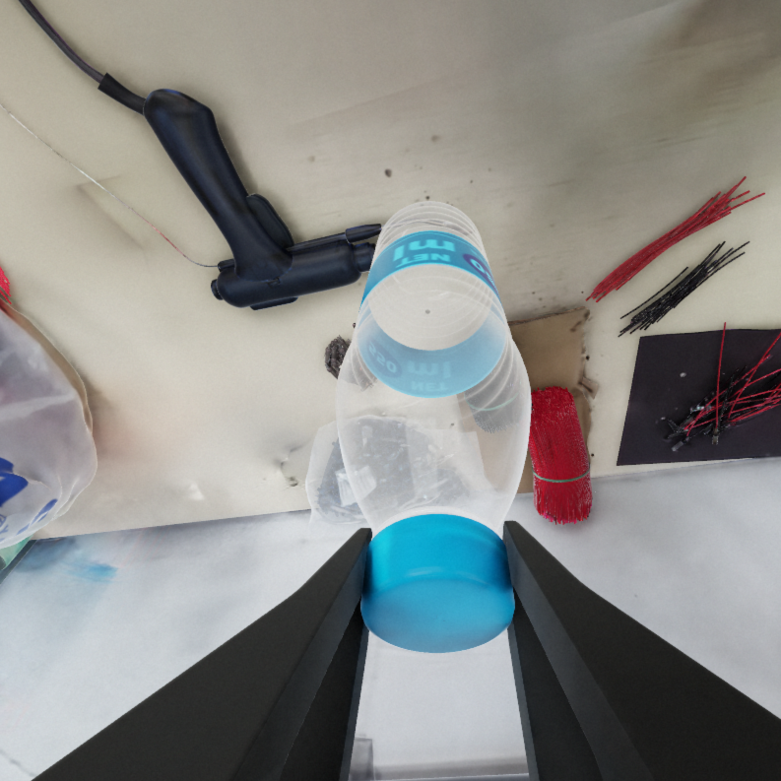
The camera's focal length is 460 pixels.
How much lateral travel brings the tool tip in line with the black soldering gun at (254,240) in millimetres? left: 126
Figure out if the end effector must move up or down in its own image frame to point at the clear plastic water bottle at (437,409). up
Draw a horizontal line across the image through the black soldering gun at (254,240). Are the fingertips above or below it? below
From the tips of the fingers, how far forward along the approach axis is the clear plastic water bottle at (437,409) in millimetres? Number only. 15
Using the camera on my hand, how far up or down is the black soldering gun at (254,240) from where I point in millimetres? up: 47
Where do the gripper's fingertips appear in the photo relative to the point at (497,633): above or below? above
